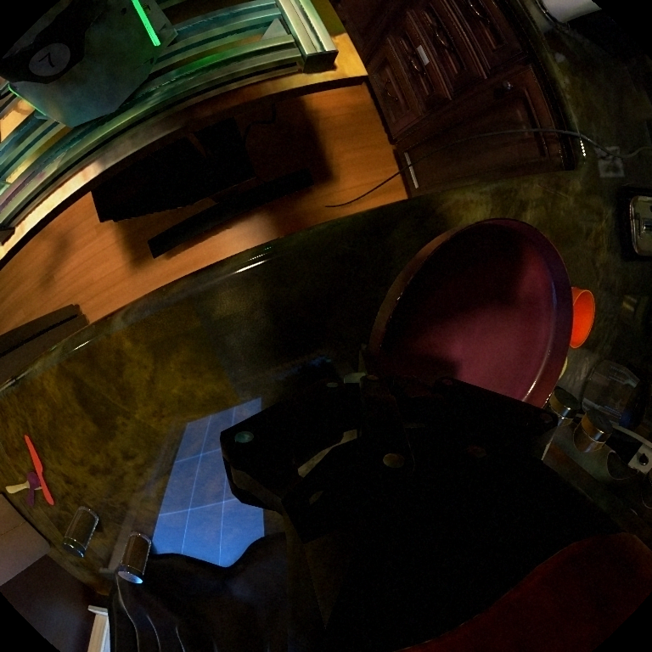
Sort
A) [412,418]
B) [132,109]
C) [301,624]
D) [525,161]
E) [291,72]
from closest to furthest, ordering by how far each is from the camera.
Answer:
[301,624]
[412,418]
[132,109]
[291,72]
[525,161]

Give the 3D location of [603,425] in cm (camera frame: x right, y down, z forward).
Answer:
(30.4, 10.9, 20.0)

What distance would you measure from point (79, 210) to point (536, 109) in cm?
164.4

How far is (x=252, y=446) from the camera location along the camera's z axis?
78 mm

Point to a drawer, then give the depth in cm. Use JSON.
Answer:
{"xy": [432, 83], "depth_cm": 61.4}

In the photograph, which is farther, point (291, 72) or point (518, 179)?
point (518, 179)

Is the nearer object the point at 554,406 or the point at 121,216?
the point at 554,406

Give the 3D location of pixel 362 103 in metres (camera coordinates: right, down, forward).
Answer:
(0.165, -0.994, 1.025)

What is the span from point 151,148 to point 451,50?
78.5 cm

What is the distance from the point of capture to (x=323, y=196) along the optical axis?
3.682 feet

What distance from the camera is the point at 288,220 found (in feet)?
3.69

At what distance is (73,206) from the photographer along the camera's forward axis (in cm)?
88.3

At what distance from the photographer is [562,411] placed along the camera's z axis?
25.1 centimetres

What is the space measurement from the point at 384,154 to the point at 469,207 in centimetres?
102.1

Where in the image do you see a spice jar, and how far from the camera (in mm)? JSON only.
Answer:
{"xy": [594, 431], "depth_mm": 200}

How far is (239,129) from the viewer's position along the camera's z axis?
970 mm

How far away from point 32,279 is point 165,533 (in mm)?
1441

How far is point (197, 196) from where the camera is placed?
0.64 metres

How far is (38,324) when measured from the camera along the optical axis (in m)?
0.70
